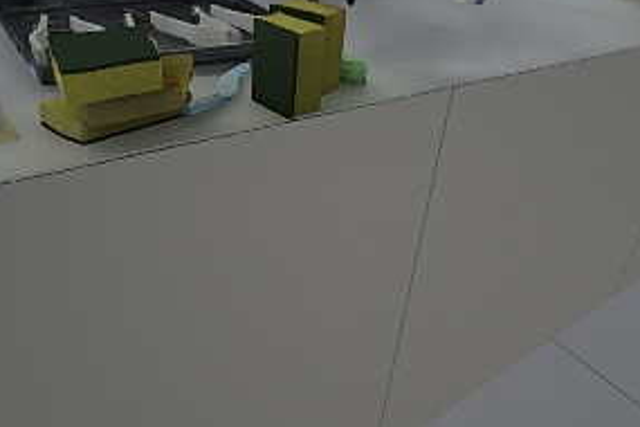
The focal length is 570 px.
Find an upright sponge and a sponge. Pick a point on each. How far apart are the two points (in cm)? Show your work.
Upright sponge: at (288, 88), depth ≈ 58.7 cm
Sponge: at (147, 104), depth ≈ 52.0 cm
Offset across the image ≈ 12.6 cm
Depth offset = 58.7 - 52.0 = 6.7 cm
Total distance = √(offset across the image² + depth offset²) = √(12.6² + 6.7²) = 14.3 cm
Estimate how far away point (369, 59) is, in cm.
80.4
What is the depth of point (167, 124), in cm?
56.3
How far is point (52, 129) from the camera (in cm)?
52.4
